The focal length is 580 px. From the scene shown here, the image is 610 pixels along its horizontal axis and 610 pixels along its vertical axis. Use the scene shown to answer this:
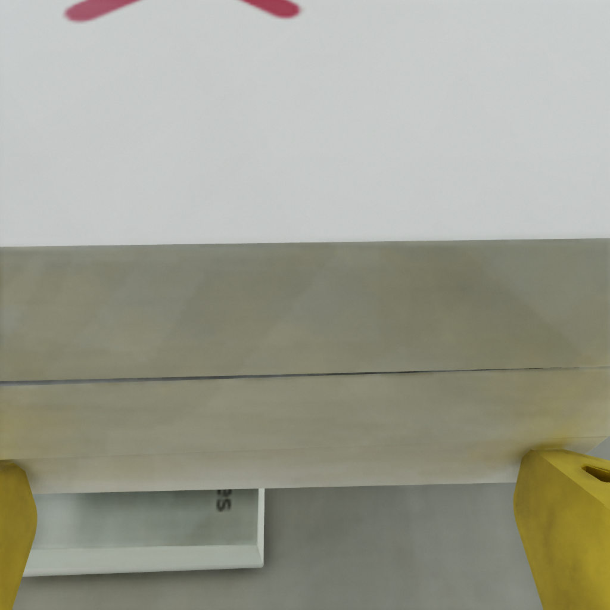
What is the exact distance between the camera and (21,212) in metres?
0.047

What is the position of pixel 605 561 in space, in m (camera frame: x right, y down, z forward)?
(0.037, 0.031, 0.071)

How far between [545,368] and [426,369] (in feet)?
0.047

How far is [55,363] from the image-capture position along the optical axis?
0.198 ft

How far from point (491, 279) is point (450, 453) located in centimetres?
4.8

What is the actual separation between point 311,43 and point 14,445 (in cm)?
6.3

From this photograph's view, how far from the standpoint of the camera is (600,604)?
7.3 cm

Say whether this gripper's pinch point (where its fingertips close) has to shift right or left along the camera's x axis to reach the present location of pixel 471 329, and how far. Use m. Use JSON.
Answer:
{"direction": "right", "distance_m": 0.021}

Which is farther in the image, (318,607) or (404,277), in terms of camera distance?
(318,607)

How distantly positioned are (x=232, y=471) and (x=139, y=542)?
0.140 ft

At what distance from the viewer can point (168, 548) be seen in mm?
124

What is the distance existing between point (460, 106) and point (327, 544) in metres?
0.142

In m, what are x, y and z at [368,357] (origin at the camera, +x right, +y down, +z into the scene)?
(0.007, 0.006, 0.062)

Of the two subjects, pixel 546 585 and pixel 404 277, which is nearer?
pixel 404 277

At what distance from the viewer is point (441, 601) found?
159mm

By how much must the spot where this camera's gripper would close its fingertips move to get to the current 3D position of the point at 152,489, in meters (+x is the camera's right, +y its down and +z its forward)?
(-0.022, 0.004, 0.008)

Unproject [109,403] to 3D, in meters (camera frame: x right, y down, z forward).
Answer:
(-0.023, 0.012, 0.068)

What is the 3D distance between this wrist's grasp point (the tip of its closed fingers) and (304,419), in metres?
0.024

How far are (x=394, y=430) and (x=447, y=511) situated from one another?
4.17 inches

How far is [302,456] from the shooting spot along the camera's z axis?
9.0 centimetres

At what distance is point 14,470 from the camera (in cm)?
8.8

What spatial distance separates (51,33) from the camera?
6.0 cm

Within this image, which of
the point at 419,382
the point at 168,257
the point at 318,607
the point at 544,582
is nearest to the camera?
the point at 168,257

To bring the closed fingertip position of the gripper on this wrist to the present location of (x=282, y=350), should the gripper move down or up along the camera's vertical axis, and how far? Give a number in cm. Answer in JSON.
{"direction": "up", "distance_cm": 2.4}

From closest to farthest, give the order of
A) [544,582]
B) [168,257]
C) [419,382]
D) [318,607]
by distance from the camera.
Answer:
[168,257] → [419,382] → [544,582] → [318,607]

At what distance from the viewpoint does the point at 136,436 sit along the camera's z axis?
7.7 cm

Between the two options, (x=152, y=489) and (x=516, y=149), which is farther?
(x=152, y=489)
